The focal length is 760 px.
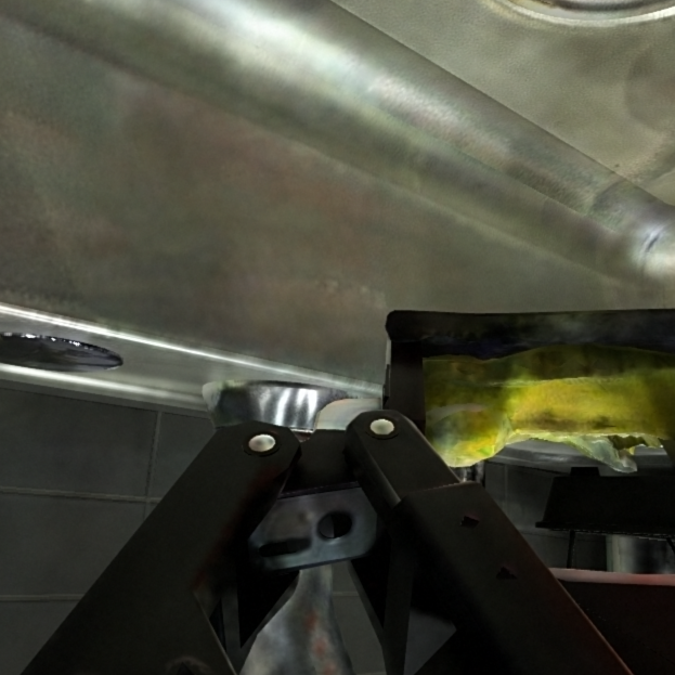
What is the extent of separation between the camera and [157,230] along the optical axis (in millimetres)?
248

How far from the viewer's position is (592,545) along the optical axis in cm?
64.3

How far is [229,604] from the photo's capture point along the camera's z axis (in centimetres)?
10.0

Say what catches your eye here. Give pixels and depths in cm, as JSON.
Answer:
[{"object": "yellow green sponge", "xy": [522, 385], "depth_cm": 14.3}]

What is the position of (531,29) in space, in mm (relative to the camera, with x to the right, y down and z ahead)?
(74, -117, 282)

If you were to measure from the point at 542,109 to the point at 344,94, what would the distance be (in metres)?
0.090

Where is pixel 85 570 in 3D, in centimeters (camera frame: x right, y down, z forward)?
(-12.3, 11.4, 37.7)

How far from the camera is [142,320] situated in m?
0.240

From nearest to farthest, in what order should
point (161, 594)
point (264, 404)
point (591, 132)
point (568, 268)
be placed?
point (161, 594) < point (264, 404) < point (591, 132) < point (568, 268)

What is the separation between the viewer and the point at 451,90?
12.22 inches

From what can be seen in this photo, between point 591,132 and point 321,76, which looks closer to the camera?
point 321,76

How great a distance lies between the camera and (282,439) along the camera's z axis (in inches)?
4.57

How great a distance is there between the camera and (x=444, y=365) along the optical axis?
147 mm

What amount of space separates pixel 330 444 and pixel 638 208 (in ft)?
1.109

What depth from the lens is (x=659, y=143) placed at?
349 mm

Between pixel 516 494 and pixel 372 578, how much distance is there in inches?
19.53

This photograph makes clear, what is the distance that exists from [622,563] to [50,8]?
0.527 meters

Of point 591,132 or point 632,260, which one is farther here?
point 632,260
